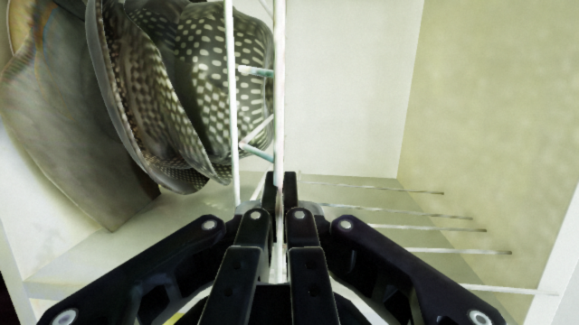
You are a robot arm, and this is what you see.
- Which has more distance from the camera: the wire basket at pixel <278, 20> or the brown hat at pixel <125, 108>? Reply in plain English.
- The brown hat is the more distant one.
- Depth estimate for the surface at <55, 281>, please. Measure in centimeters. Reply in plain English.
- 22.3 centimetres from the camera.
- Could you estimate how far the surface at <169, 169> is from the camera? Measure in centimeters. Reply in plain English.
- Roughly 31.7 centimetres.
